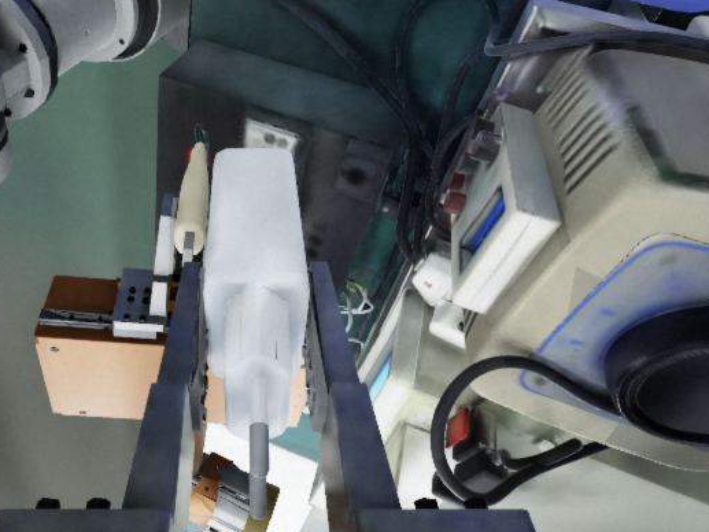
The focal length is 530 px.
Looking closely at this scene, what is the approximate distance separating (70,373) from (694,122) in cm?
35.0

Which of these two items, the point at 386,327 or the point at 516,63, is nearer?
the point at 516,63

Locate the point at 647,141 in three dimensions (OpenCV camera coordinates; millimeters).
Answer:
(134, -61, 285)

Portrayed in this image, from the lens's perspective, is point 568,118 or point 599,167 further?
point 568,118

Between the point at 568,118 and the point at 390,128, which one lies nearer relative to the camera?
the point at 568,118

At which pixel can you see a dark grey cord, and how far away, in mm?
(599, 36), 362 mm

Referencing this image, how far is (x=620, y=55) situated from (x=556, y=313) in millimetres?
163

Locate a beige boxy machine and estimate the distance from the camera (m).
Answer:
[605, 246], 0.287 m

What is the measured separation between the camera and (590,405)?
35.7 cm

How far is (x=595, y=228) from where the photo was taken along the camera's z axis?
0.935 ft

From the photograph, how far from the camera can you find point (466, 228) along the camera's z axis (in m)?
0.377

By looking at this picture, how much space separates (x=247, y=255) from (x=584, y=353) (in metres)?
0.270

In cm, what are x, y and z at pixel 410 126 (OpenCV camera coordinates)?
(4.5, -12.9, 49.8)

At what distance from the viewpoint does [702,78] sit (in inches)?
13.47

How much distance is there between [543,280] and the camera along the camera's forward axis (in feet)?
1.019

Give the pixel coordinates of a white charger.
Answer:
(259, 325)

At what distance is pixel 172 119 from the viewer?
50.5 centimetres

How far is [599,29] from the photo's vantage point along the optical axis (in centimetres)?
36.9

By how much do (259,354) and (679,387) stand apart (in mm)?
281

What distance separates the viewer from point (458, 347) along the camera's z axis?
1.707ft
